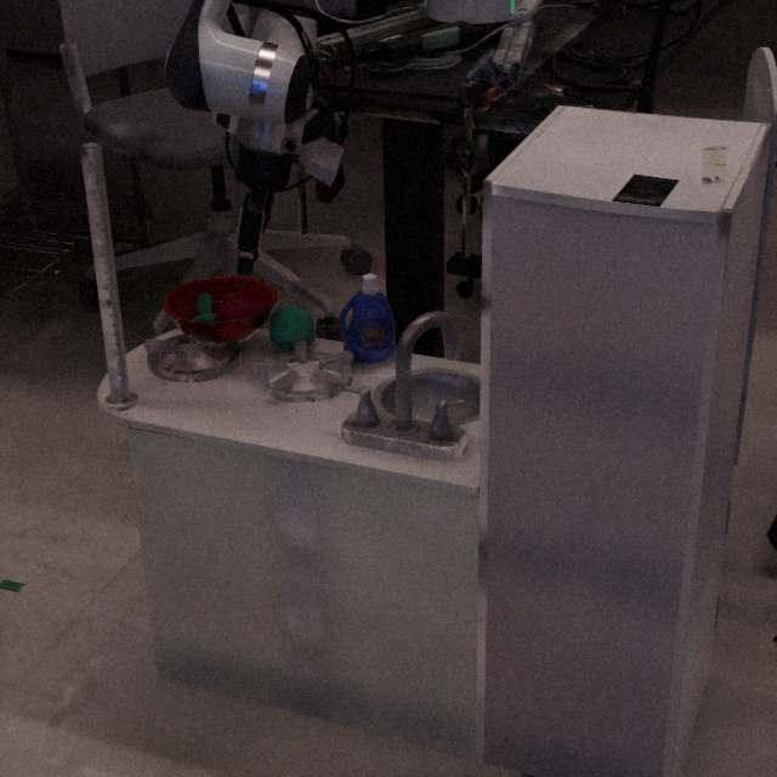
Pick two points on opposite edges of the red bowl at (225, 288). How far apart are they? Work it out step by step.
Real size ≈ 14.2 cm
Endpoints: (166, 310), (270, 310)
Size in pixels = 270 − 166 = 104 px
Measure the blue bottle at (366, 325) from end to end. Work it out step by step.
Real size ≈ 9.7 cm
Endpoints: (362, 295), (373, 362)
Size in pixels = √((373 − 362)² + (362 − 295)²) = 68 px
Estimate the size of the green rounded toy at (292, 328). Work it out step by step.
Real size ≈ 6.3 cm
Endpoints: (292, 305), (292, 350)
Size in pixels = 350 − 305 = 45 px
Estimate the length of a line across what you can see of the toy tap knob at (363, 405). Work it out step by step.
Real size ≈ 5.0 cm
Endpoints: (357, 388), (371, 425)
Size in pixels = √((371 − 357)² + (425 − 388)²) = 40 px
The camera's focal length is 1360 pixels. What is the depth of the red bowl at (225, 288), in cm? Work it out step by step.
Depth = focal length × real size ÷ size in pixels = 1360 × 14.2 ÷ 104 = 185.7 cm
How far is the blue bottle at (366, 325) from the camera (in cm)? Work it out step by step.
Depth = focal length × real size ÷ size in pixels = 1360 × 9.7 ÷ 68 = 194.0 cm
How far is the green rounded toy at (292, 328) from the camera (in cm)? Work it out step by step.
Depth = focal length × real size ÷ size in pixels = 1360 × 6.3 ÷ 45 = 190.4 cm
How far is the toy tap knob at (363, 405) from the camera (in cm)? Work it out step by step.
Depth = focal length × real size ÷ size in pixels = 1360 × 5.0 ÷ 40 = 170.0 cm
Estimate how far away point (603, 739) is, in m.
1.698
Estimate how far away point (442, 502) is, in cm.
163.5
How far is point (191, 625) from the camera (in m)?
1.894
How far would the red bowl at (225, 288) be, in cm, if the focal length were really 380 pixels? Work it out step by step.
Depth = focal length × real size ÷ size in pixels = 380 × 14.2 ÷ 104 = 51.9 cm
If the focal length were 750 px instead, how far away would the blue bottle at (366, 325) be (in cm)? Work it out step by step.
Depth = focal length × real size ÷ size in pixels = 750 × 9.7 ÷ 68 = 107.0 cm
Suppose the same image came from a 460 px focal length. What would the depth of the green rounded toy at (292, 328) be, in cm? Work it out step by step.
Depth = focal length × real size ÷ size in pixels = 460 × 6.3 ÷ 45 = 64.4 cm
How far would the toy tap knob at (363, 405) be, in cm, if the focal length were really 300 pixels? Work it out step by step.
Depth = focal length × real size ÷ size in pixels = 300 × 5.0 ÷ 40 = 37.5 cm
